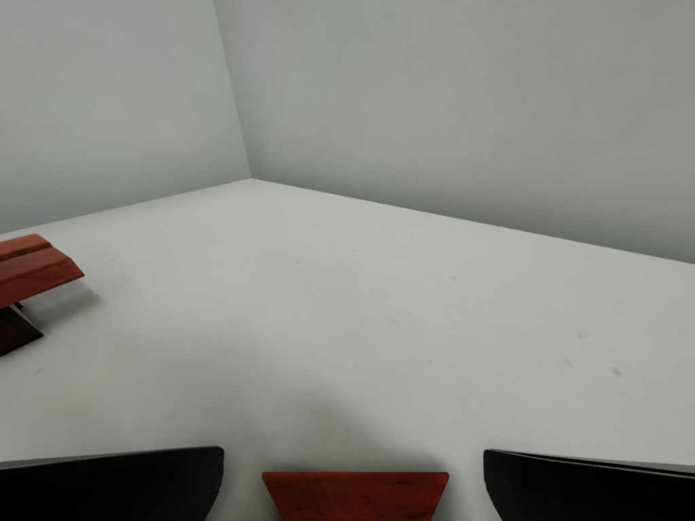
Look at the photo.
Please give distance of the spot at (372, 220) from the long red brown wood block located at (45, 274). The distance is about 286mm.
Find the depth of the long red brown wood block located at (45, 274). 125mm from the camera.
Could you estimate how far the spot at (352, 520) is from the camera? I'd estimate 57mm.
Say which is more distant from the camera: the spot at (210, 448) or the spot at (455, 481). Farther: the spot at (455, 481)
